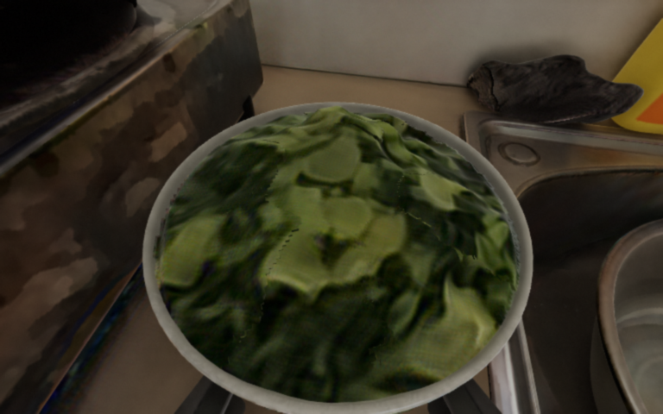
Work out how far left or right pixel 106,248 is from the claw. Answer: About 10.7 cm to the left, I think.
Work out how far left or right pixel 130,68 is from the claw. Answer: About 9.9 cm to the left, I think.
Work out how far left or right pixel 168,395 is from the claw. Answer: About 8.2 cm to the left, I think.
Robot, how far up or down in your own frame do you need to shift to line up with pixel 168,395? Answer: About 2.4 cm down.
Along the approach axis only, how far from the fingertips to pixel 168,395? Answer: Approx. 1.5 cm.
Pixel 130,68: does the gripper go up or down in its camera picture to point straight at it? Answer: Should be up.
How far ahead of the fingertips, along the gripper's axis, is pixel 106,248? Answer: 1.4 cm in the pointing direction.
